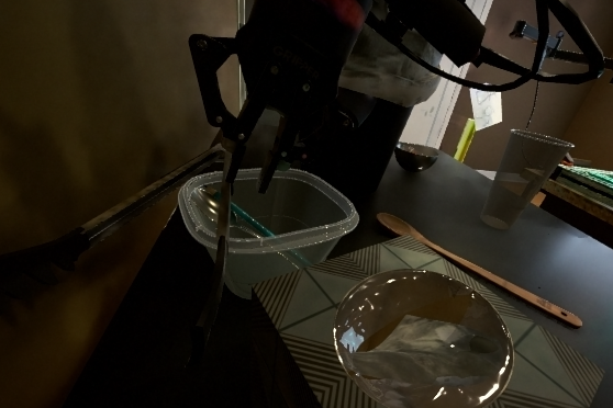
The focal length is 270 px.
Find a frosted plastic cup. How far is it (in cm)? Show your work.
Position in the image: (517, 159)
Endpoints: (510, 227), (543, 135)
Size in the image = √((543 - 510)² + (227 - 135)²) = 98 px
Real size ≈ 17.9 cm
Distance from the camera = focal length · real size / size in the image = 270 · 17.9 / 98 = 49.3 cm
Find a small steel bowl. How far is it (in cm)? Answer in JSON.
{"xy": [412, 163], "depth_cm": 69.8}
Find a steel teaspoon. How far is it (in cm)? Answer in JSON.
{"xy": [208, 205], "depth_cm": 28.6}
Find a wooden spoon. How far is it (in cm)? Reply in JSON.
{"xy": [557, 313], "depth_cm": 33.0}
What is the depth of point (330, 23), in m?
0.175
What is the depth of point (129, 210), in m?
0.202
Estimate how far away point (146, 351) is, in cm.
21.2
